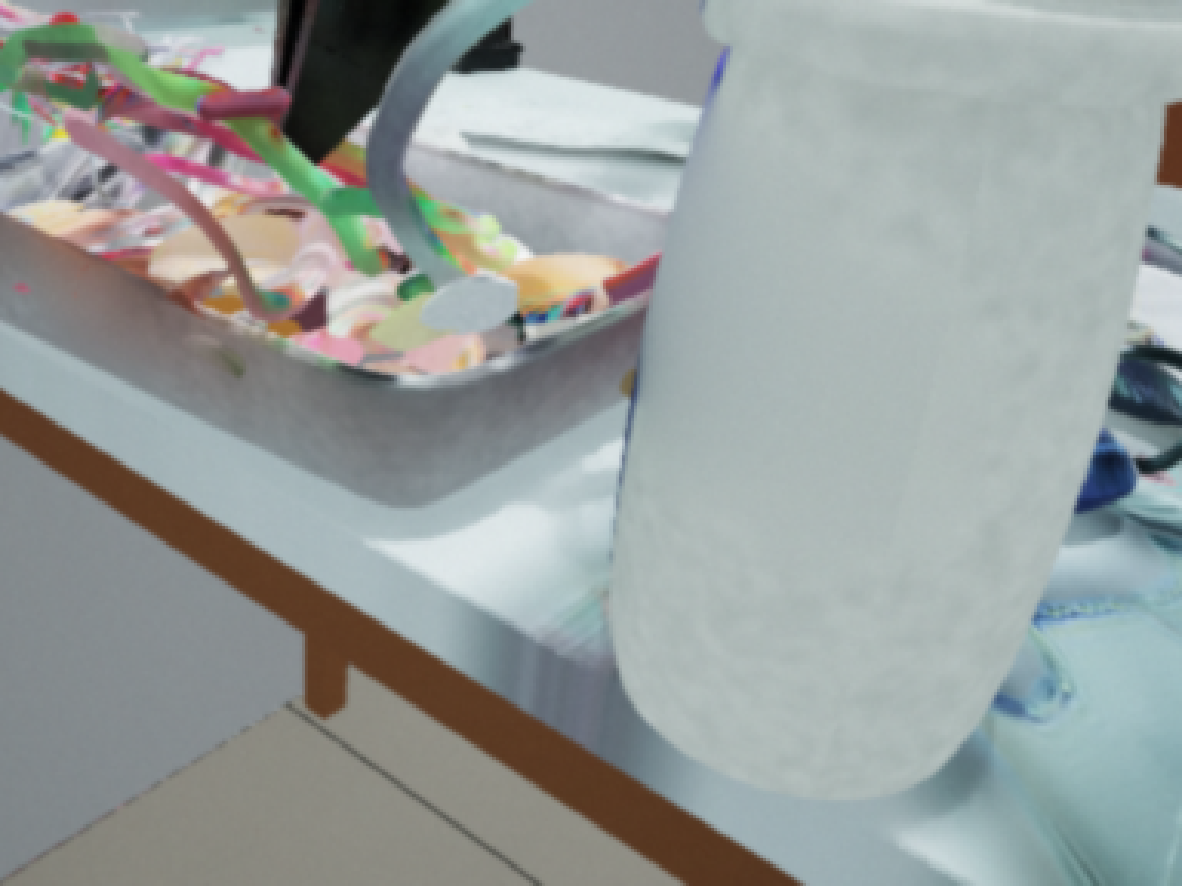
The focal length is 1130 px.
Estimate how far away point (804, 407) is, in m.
0.18
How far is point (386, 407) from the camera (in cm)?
27.1
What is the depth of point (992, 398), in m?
0.17
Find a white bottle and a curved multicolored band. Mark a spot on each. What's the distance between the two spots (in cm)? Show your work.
White bottle: at (798, 358), depth ≈ 17.4 cm
Curved multicolored band: at (389, 115), depth ≈ 26.1 cm
Offset in the image plane ≈ 9.5 cm
Depth offset = 26.1 - 17.4 = 8.7 cm
Distance = sqrt(offset in the image plane^2 + depth offset^2) = sqrt(9.5^2 + 8.7^2) = 12.9 cm
